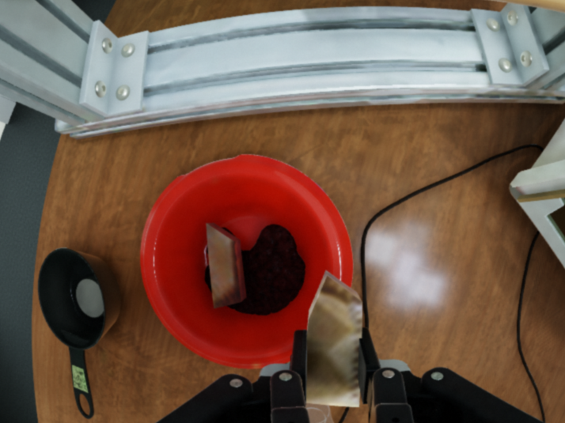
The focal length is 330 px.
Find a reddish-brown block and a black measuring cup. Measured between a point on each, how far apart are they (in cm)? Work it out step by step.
Reddish-brown block: pixel (225, 295), depth ≈ 22.3 cm
Black measuring cup: pixel (62, 267), depth ≈ 23.4 cm
Gap in the image plane ≈ 16.8 cm
Depth gap = 23.4 - 22.3 = 1.1 cm
Distance = sqrt(gap in the image plane^2 + depth gap^2) = sqrt(16.8^2 + 1.1^2) = 16.8 cm
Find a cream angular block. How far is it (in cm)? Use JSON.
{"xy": [330, 338], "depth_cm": 14.3}
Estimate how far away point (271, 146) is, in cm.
26.3
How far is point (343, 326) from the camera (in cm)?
14.3
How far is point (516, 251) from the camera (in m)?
0.251
